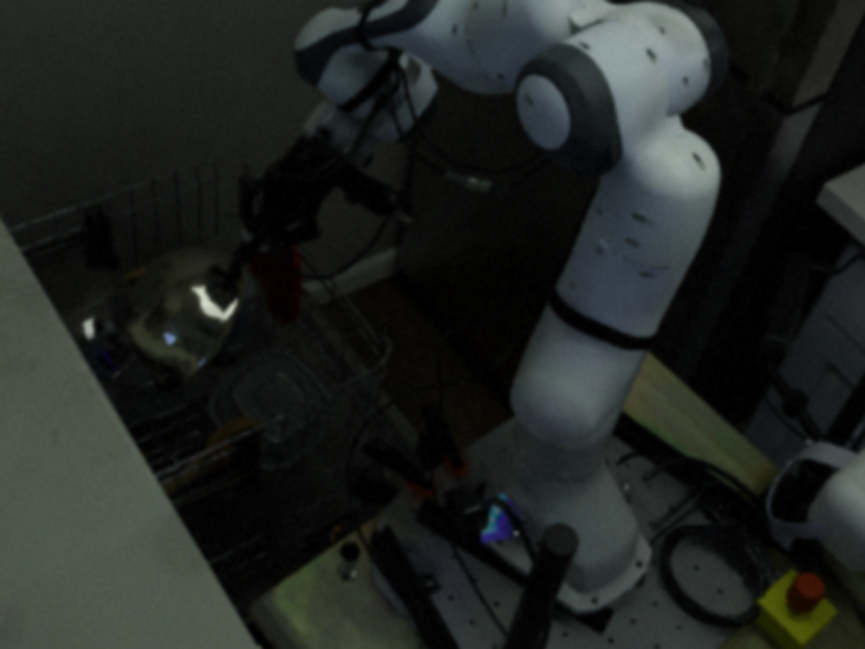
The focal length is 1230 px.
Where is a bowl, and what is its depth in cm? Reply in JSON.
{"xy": [186, 282], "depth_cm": 148.6}
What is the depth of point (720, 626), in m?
1.516
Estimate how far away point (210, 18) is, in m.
2.034
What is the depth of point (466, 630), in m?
1.483
